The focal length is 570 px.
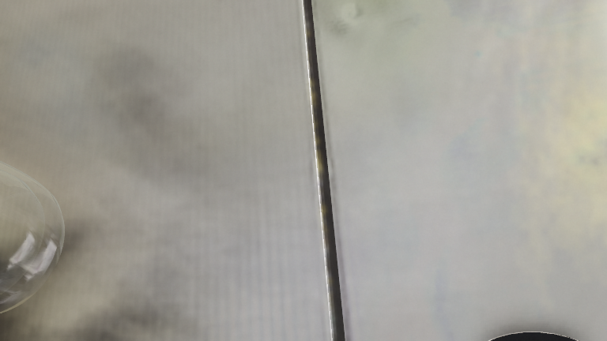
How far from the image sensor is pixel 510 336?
6.73 inches

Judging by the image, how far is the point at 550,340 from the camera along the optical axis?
16.8cm

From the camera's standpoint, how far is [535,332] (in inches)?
6.68

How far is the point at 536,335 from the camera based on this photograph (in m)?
0.169

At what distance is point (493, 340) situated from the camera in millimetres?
172

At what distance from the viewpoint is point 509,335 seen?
17.1cm

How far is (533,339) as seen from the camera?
0.555 feet

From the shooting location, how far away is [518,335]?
171mm
